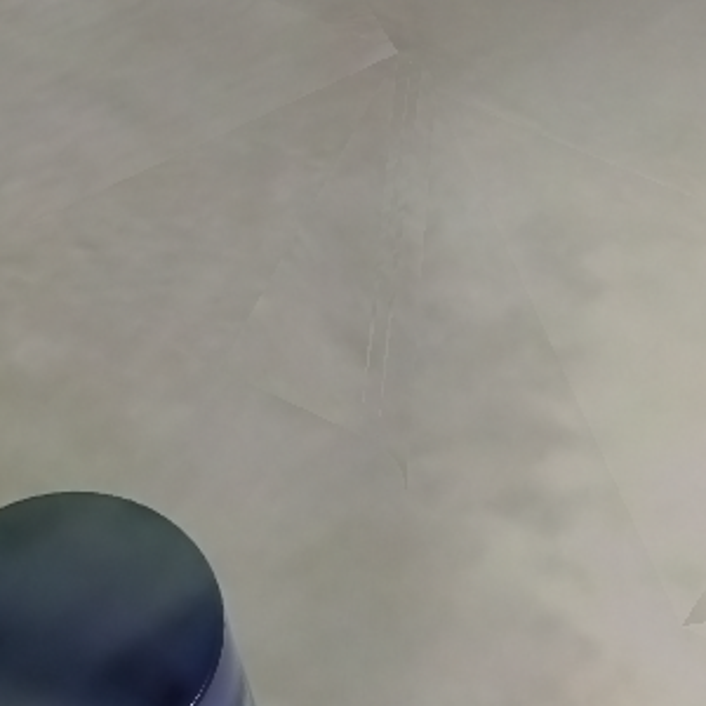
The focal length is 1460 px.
Say the depth of the point at (631, 340). (Unit: millimeters)
~483 mm
Is the point at (64, 408) further away from the camera than the point at (76, 118)? Reply YES or NO.
NO
Find how much deeper the point at (123, 161) is than the point at (340, 650) in this image. (Unit: millimeters)
~104 mm
Let me know the depth of the point at (502, 285). (Unit: millimeters)
~493 mm
Give me the range from the camera to the point at (436, 241). (Unit: millimeters)
~503 mm
